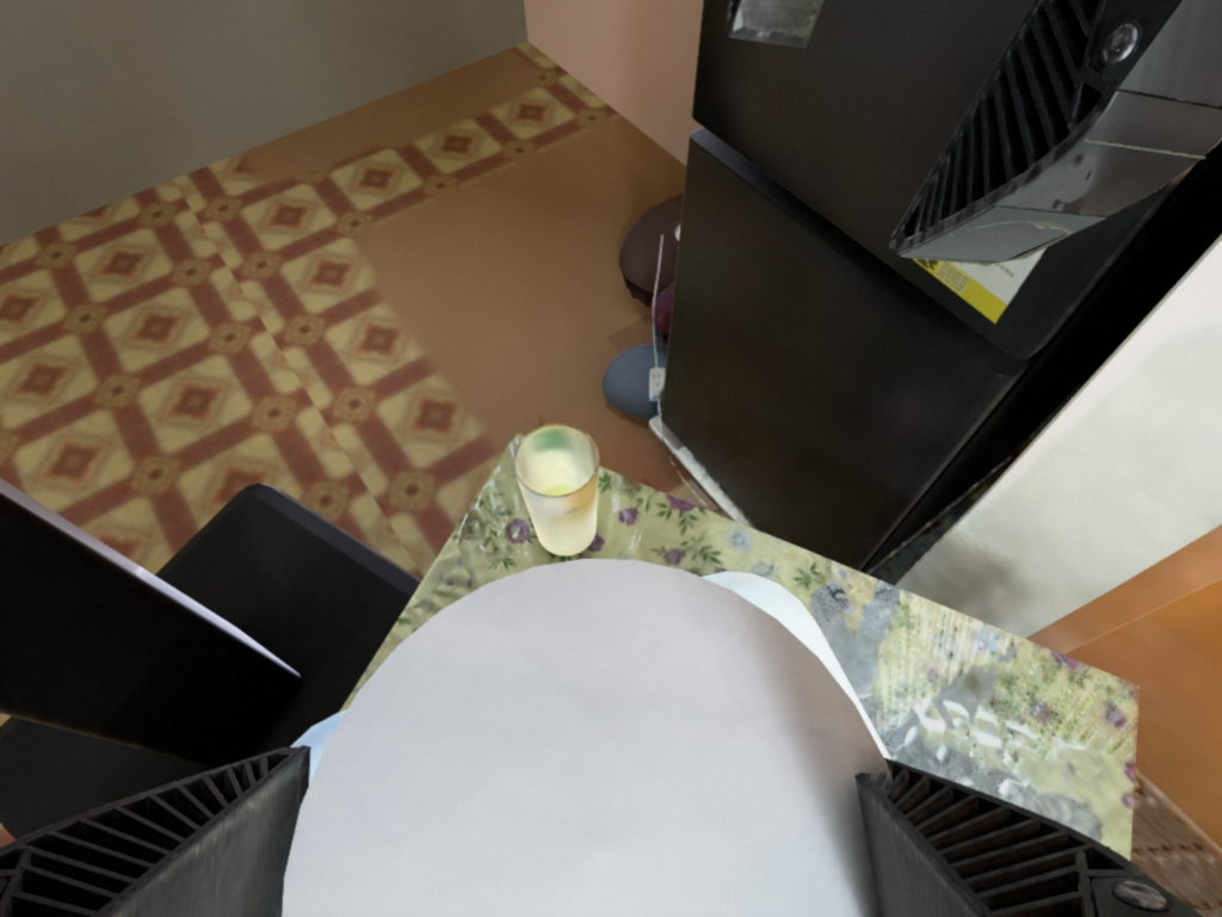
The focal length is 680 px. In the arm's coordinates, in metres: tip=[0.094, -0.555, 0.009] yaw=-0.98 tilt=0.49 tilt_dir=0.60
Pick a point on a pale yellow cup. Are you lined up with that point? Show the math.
Pale yellow cup: pixel (554, 455)
Spot straight below the gripper: (606, 793)
Offset right in the picture ~ -0.050 m
Offset up in the picture ~ 0.285 m
Picture right, in the arm's axes = (cos(yaw), sin(yaw)) = (cos(-0.98), sin(-0.98)) = (0.557, -0.830)
Picture up, in the arm's axes = (-sin(yaw), cos(yaw)) = (0.830, 0.557)
Move = offset right * picture right + offset up * picture up = -0.050 * (0.557, -0.830) + 0.285 * (0.830, 0.557) = (0.209, 0.200) m
New position = tip + move = (0.094, -0.555) + (0.209, 0.200) = (0.303, -0.355) m
Distance to move = sqrt(0.209**2 + 0.200**2) = 0.289 m
Lined up (within 0.02 m)? 0.289 >= 0.02, so no
